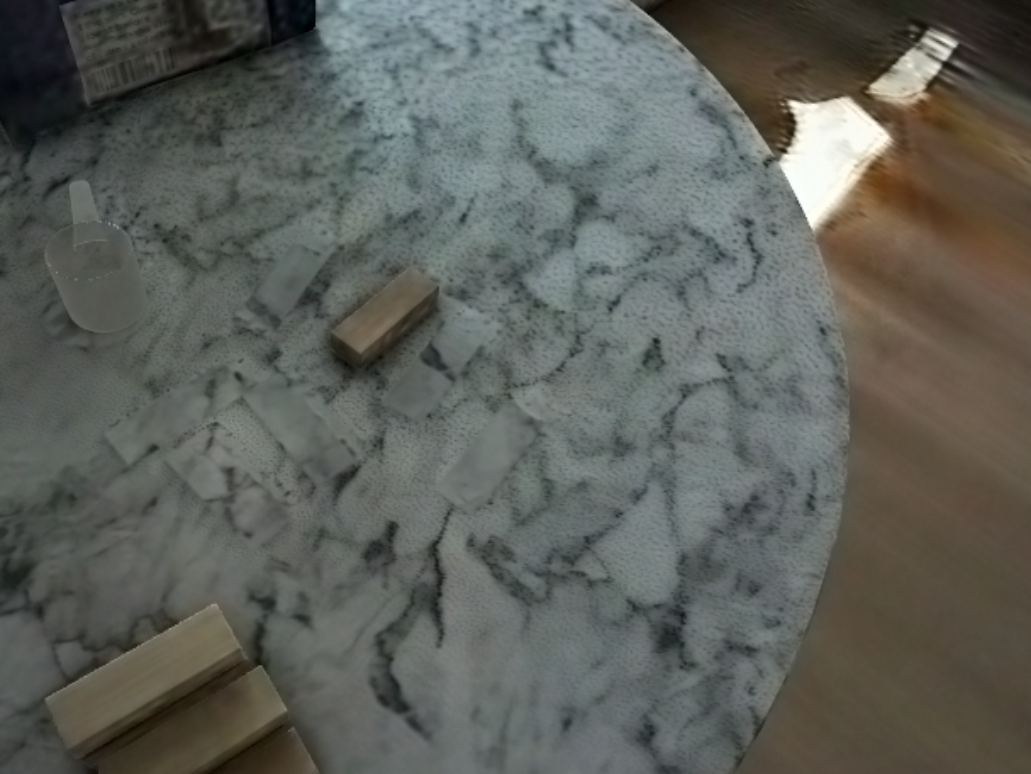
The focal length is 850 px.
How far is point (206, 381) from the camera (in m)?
0.499
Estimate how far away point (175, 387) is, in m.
0.494
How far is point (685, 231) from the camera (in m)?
0.628
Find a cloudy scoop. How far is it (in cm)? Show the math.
Location: (83, 250)
Edges: (72, 216), (122, 329)
Size in pixels = √((122 − 72)² + (329 − 216)²) = 124 px
Physical size ≈ 7.6 cm
Distance = focal length × physical size ÷ size in pixels = 850 × 7.6 ÷ 124 = 52.1 cm
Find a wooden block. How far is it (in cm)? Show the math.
Location: (133, 700)
Edges: (127, 651), (159, 709)
Size in pixels = √((159 − 127)² + (709 − 651)²) = 66 px
Physical size ≈ 2.8 cm
Distance = focal length × physical size ÷ size in pixels = 850 × 2.8 ÷ 66 = 36.1 cm
